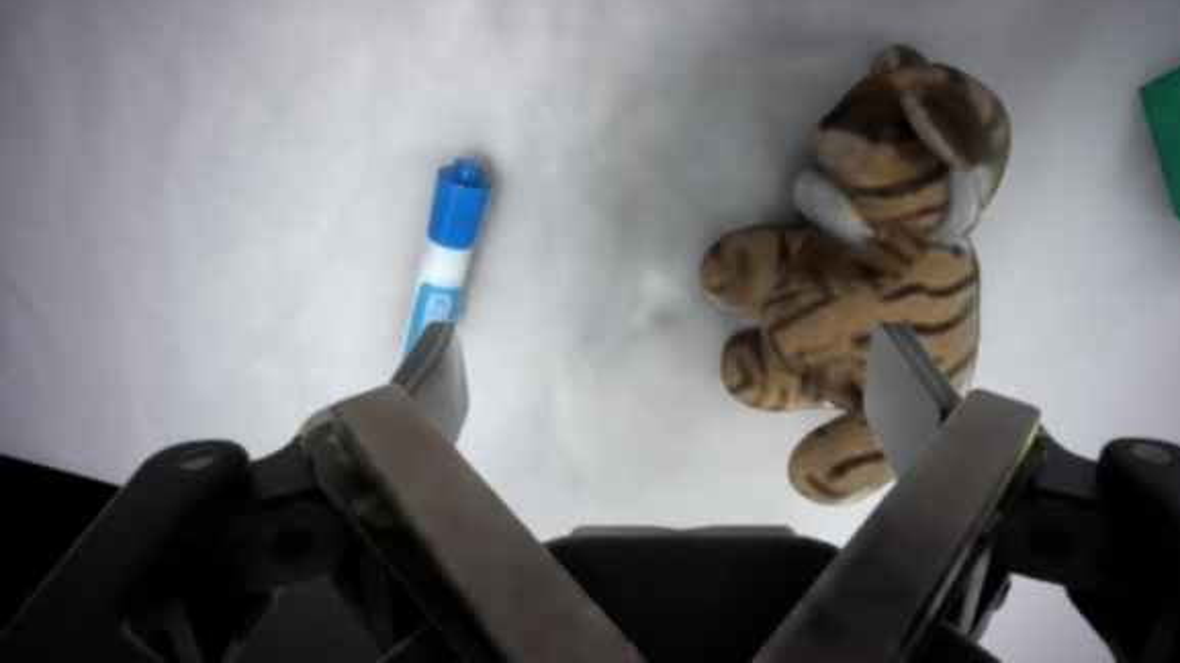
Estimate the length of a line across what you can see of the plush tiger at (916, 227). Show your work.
Physical size ≈ 12.5 cm
Edge pixels: (763, 409), (1008, 120)
Apparent size = √((1008 - 763)² + (409 - 120)²) = 379 px
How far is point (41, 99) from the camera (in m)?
0.254
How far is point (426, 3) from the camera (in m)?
0.243
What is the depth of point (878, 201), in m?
0.215
